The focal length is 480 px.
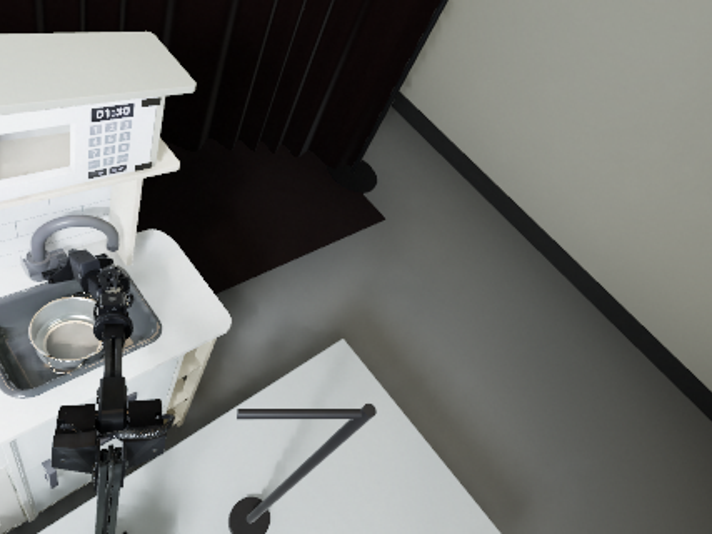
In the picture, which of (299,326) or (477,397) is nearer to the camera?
(299,326)

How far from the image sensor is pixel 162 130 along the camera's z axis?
1840 mm

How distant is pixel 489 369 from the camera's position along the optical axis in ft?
6.131

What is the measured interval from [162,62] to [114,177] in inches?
6.62

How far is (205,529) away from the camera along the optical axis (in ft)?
2.560

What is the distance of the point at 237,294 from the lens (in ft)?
5.263

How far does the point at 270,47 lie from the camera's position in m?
1.762

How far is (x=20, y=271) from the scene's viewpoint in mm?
792

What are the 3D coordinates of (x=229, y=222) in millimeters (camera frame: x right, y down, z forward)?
(-470, -164, 1772)

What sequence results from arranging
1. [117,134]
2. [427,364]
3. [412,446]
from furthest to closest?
[427,364] → [412,446] → [117,134]

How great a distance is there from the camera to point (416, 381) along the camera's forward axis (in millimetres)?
1690

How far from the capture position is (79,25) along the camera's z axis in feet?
4.238

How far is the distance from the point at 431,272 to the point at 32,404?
1.608 meters

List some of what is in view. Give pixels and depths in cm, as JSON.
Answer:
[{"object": "microwave door", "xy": [15, 151], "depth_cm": 54.1}, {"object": "tap spout", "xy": [107, 227], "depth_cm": 76.9}]

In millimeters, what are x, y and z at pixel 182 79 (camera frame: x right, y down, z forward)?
(-228, -246, 625)

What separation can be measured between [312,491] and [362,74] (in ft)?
5.114

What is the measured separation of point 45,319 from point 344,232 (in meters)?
1.305

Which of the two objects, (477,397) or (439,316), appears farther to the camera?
(439,316)
